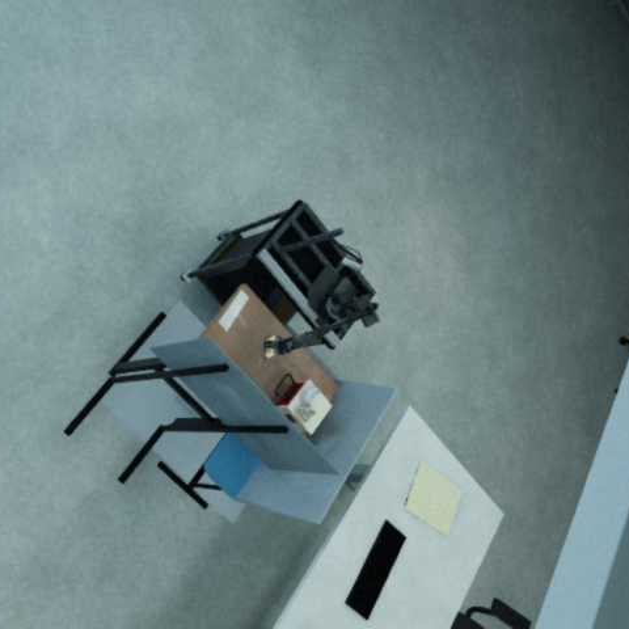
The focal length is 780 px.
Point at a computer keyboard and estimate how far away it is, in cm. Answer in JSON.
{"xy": [381, 552], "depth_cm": 303.1}
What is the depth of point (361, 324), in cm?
408.0
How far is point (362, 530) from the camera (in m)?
3.011
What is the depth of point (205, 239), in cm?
357.6
